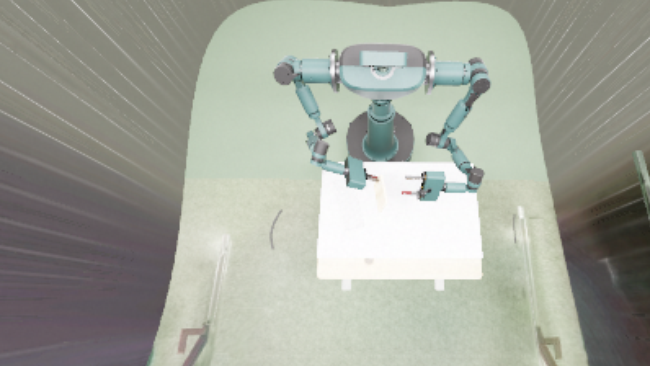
distant one of point column 363, row 138, point column 382, row 79 = point column 363, row 138
farther object (point column 353, row 141 | point column 431, row 190) = point column 353, row 141
point column 368, row 64 distance from lens = 103cm
depth order point column 351, row 64 vs point column 397, row 159 - farther = point column 397, row 159
